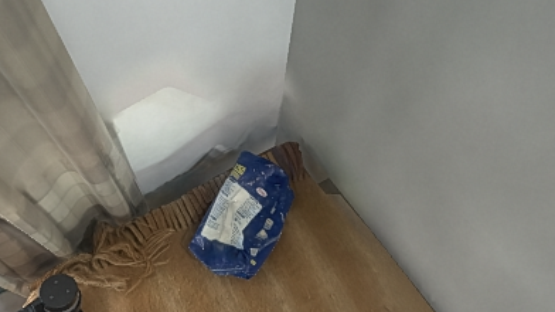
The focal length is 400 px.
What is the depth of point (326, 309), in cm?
80.9
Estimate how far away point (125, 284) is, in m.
0.815
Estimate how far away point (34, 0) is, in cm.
47.9
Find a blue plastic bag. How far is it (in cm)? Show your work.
Position in the image: (241, 204)
Edges: (215, 273), (277, 165)
Span in the image = √((277 - 215)² + (273 - 165)²) = 125 px
Physical span ≈ 27.4 cm
Depth = focal length · physical span / span in the image = 400 · 27.4 / 125 = 87.7 cm
